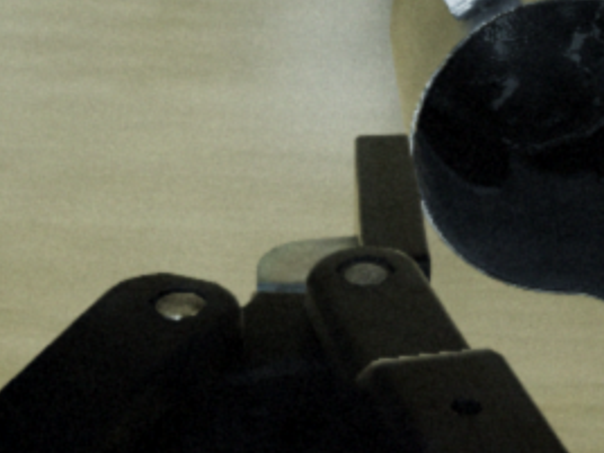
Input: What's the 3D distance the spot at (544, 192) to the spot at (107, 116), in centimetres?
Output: Roughly 12.3 centimetres.
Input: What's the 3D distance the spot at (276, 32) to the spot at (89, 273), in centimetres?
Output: Roughly 9.5 centimetres.
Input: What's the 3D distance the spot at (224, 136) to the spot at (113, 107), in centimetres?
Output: Roughly 3.2 centimetres.
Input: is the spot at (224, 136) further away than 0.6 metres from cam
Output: No.
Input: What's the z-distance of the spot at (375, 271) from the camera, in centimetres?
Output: Around 12.6 centimetres.
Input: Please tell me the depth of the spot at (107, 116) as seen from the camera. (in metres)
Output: 0.351 metres, roughly.
